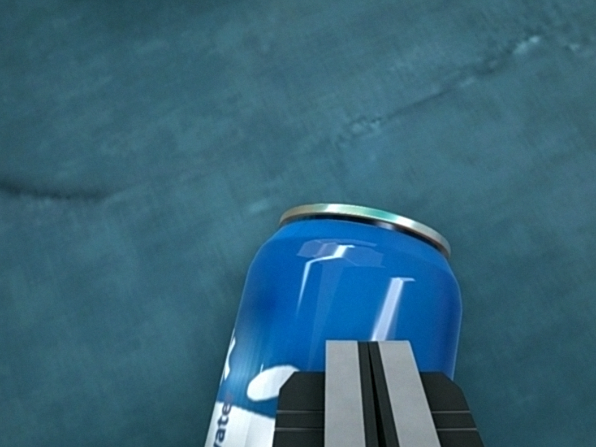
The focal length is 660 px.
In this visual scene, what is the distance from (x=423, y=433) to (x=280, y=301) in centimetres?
9.0

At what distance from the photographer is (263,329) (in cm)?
17.1

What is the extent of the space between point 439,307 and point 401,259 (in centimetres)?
1.6

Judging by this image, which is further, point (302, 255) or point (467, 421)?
point (302, 255)

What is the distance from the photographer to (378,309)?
0.165 meters

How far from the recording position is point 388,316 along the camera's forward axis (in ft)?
0.541

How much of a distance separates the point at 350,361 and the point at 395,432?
0.018 meters

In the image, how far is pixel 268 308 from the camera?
0.173m

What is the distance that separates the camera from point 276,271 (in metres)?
0.176

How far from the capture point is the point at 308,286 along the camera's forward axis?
169 mm

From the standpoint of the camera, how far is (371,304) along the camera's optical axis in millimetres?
165

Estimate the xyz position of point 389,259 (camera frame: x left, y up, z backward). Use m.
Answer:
(-0.023, -0.009, -0.170)

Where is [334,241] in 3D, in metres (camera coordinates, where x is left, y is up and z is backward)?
(-0.009, -0.005, -0.173)

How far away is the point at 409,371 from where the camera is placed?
0.097 meters

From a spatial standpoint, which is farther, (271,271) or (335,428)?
(271,271)

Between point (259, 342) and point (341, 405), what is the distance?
3.26 inches

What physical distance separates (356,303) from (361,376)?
69mm

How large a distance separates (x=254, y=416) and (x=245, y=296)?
36 mm

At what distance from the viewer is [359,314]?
0.164 m

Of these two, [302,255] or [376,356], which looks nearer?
[376,356]

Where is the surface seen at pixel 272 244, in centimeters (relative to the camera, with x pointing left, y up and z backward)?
(0.7, -0.6, -18.4)
